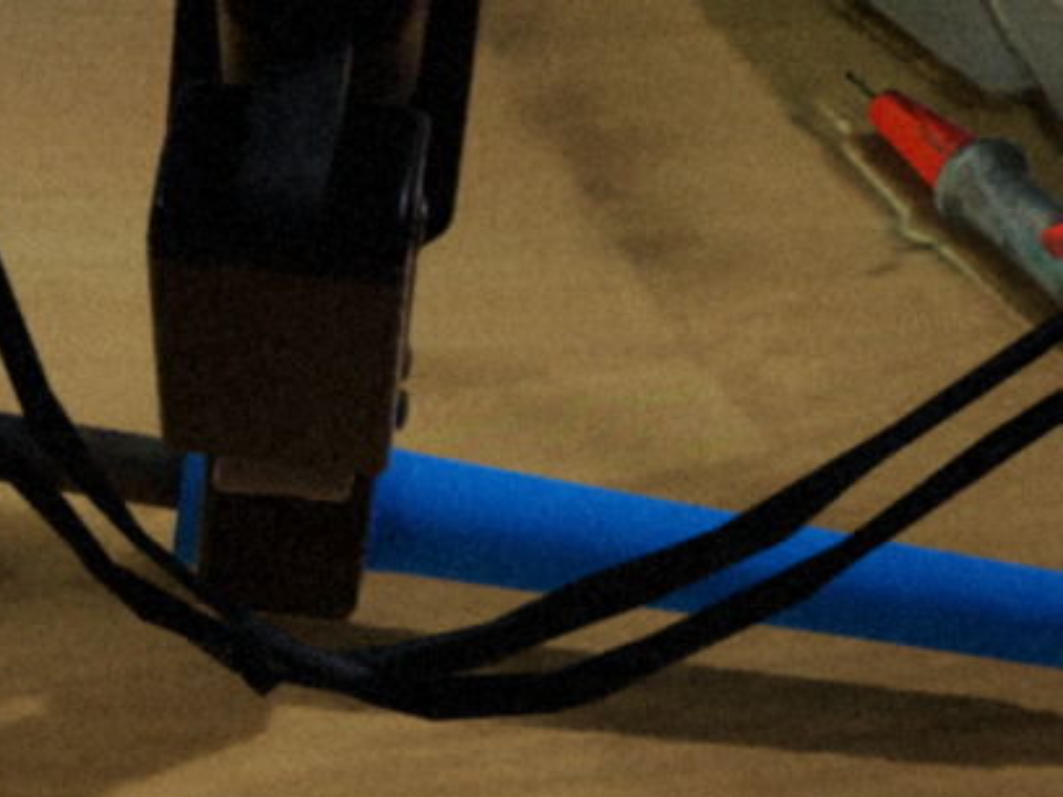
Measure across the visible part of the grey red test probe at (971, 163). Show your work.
Real size ≈ 1.4 cm
Edge pixels: (938, 210), (991, 138)
Size in pixels = √((991 - 938)² + (210 - 138)²) = 89 px
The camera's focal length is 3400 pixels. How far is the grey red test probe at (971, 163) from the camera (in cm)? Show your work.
Distance = focal length · real size / size in pixels = 3400 · 1.4 / 89 = 53.5 cm
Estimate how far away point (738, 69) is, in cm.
58.6
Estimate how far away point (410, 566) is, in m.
0.450
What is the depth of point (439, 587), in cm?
47.4
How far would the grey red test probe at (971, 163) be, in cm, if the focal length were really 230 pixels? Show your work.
Distance = focal length · real size / size in pixels = 230 · 1.4 / 89 = 3.6 cm
